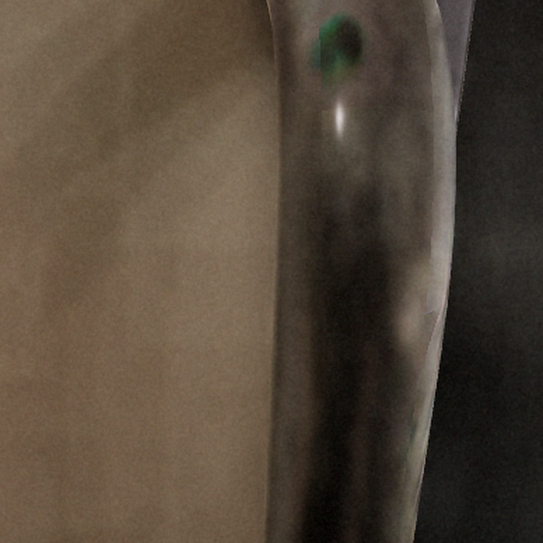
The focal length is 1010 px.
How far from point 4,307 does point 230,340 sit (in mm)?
24

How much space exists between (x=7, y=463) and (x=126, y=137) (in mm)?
43

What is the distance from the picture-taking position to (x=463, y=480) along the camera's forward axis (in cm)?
59.2

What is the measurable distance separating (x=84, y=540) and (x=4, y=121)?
0.176ft

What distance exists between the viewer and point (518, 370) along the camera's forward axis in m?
0.56

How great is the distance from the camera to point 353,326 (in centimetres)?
6.4

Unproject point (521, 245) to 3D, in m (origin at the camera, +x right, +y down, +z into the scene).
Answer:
(0.128, -0.013, 0.520)

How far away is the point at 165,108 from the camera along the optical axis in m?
0.10

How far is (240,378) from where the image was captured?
113 mm

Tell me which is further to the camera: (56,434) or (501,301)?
(501,301)

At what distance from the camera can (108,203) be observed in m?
0.10

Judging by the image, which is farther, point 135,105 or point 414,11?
point 135,105

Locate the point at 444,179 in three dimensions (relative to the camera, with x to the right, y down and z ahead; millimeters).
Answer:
(11, -6, 65)

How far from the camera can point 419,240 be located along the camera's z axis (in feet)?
0.21

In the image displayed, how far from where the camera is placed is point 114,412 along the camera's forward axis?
11.4 cm

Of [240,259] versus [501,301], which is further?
[501,301]

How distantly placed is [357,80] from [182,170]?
40 millimetres

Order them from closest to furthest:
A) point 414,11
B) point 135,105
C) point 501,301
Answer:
point 414,11 → point 135,105 → point 501,301

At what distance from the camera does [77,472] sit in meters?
0.12

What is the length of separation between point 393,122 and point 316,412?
20 mm

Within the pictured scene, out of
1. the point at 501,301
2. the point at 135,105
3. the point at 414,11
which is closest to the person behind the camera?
the point at 414,11

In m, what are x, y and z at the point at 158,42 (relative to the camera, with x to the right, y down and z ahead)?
(-0.010, -0.021, 0.094)

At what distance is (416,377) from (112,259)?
4.6 cm
